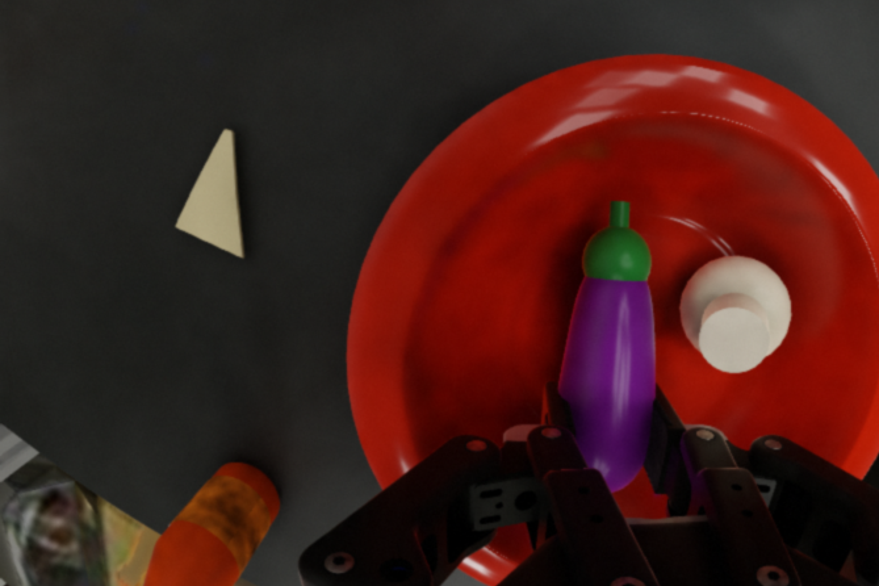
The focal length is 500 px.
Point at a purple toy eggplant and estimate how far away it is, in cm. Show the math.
Location: (599, 352)
Endpoints: (566, 346), (653, 346)
Apparent size = 653 - 566 = 87 px
True size ≈ 2.6 cm
Distance = focal length * true size / apparent size = 500 * 2.6 / 87 = 14.9 cm
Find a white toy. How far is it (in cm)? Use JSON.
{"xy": [745, 306], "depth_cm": 13.6}
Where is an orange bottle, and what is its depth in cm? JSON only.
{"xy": [213, 552], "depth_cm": 14.9}
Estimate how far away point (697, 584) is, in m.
0.076
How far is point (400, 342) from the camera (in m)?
0.127
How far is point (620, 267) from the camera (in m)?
0.138
